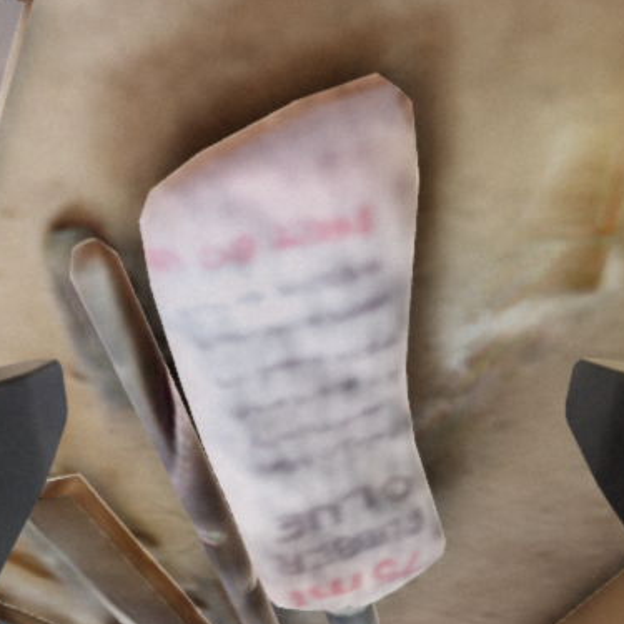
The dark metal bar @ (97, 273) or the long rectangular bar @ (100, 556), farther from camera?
The more distant is the long rectangular bar.
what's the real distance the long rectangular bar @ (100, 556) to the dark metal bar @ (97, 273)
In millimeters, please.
107 mm
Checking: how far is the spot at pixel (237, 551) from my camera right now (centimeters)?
I'd estimate 20.7 cm.
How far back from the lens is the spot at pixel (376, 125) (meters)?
0.123 m from the camera.
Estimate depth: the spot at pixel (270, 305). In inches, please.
Roughly 5.5 in from the viewpoint.
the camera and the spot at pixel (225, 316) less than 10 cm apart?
no
